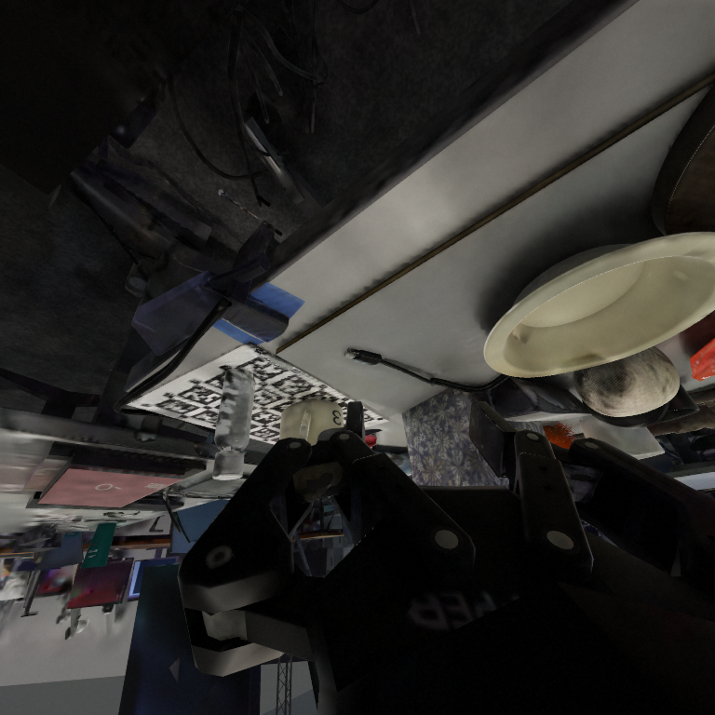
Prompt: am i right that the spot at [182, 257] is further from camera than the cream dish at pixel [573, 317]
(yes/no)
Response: yes

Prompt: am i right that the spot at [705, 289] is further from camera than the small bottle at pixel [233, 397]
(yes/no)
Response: no

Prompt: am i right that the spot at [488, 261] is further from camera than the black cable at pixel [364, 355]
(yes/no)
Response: no

